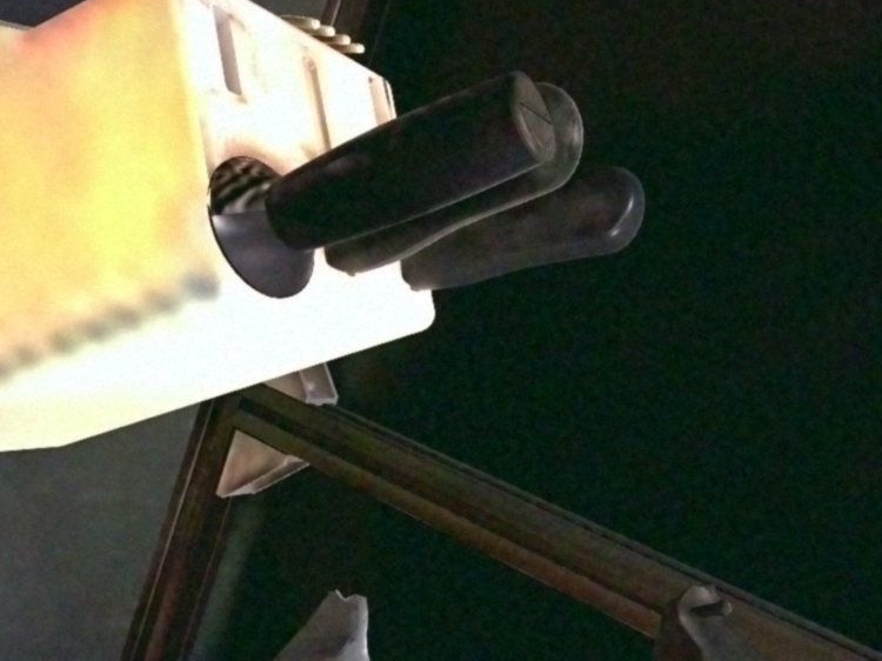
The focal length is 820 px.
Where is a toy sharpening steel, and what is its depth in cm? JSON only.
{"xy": [450, 137], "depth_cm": 12.2}
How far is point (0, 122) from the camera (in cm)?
16.4
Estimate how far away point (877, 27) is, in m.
0.26
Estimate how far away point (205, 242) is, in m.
0.14
